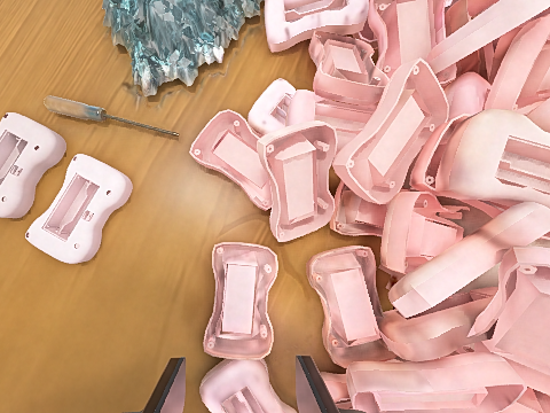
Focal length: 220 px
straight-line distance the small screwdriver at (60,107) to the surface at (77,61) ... 5.6cm
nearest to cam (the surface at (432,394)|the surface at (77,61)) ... The surface at (432,394)
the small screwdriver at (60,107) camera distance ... 15.8cm
